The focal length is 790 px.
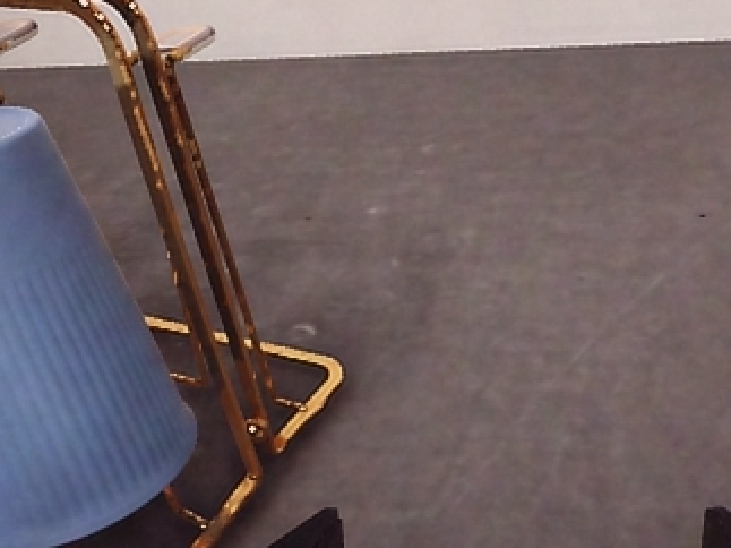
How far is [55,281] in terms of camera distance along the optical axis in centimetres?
22.2

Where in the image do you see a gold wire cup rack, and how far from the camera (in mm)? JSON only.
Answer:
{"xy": [170, 112], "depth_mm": 239}

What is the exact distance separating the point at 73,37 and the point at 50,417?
25.32 inches

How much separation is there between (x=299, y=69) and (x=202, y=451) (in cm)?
46.0

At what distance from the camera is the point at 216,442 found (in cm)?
32.7

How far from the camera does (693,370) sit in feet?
1.027

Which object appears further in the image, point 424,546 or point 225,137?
point 225,137

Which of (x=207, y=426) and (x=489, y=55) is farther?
(x=489, y=55)

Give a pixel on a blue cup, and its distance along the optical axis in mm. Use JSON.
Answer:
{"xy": [1, 334], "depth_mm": 216}

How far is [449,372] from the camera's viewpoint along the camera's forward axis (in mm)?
339

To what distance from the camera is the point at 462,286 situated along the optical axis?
1.293ft

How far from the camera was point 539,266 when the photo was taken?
399 millimetres

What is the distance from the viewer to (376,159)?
53.7cm

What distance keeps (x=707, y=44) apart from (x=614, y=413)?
1.477 ft

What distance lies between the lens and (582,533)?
0.836ft

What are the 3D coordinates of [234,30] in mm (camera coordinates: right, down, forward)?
(-111, -211, 749)

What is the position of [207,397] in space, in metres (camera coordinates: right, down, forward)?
(-0.068, 0.055, 0.353)

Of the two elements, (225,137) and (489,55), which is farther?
(489,55)

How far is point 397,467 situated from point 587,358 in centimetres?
9.8
